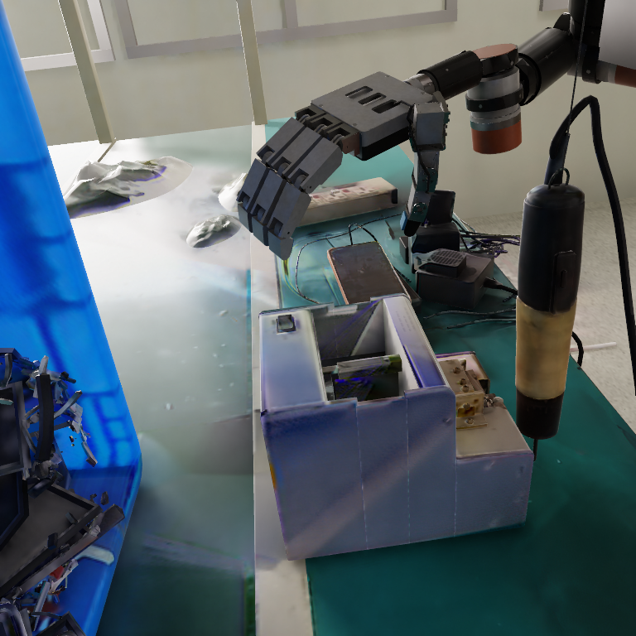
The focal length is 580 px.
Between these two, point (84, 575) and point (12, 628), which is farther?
point (84, 575)

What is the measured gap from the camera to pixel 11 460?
0.341 meters

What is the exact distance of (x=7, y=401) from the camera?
347mm

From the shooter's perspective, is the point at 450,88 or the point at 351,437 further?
the point at 450,88

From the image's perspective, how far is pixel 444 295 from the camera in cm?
73.1

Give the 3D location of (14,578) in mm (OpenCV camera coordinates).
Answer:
(-170, 146, 326)

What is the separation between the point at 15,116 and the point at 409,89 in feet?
1.539

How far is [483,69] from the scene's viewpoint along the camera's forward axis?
0.752m

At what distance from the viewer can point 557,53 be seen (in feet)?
2.784

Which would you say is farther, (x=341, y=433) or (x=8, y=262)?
(x=8, y=262)

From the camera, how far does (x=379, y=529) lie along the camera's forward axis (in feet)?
1.410

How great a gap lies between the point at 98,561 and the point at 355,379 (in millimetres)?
242

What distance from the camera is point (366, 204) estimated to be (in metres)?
1.018

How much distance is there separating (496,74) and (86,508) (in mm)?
702

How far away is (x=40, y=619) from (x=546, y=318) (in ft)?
1.362

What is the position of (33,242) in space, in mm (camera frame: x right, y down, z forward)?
(-203, -54, 416)

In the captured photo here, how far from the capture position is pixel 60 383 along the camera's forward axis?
407mm

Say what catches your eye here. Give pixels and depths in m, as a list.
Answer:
- black power supply (434,278): 0.726 m
- pale stepped machine (362,387): 0.434 m
- beige power strip (383,195): 1.020 m
